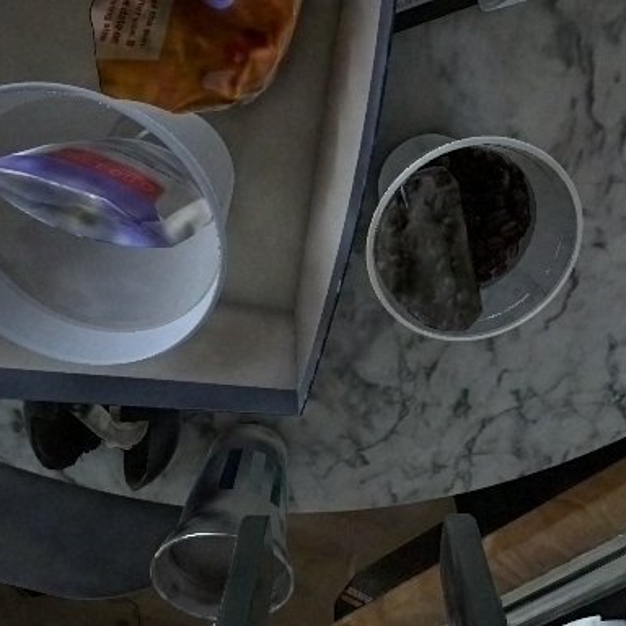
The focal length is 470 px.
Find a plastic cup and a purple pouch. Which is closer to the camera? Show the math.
Plastic cup: at (437, 281), depth: about 22.4 cm
Purple pouch: at (116, 201), depth: about 20.3 cm
Compare the depths: 20.3 < 22.4
Answer: purple pouch
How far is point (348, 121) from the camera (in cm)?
23.9
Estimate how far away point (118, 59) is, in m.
0.218
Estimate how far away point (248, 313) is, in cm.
35.0
